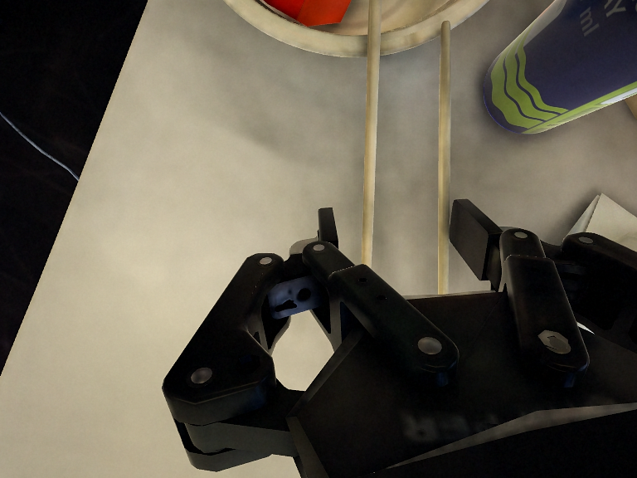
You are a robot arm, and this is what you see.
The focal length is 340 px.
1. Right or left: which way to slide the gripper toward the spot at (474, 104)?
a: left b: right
b
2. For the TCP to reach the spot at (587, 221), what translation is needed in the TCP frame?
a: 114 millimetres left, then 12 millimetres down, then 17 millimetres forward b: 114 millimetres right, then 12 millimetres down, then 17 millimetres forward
b
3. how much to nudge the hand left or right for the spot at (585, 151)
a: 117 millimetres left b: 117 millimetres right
b
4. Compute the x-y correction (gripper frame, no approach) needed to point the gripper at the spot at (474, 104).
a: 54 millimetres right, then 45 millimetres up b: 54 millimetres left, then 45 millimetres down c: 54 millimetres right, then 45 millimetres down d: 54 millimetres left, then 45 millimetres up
a
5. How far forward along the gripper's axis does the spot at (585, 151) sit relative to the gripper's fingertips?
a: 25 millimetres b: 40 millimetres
b
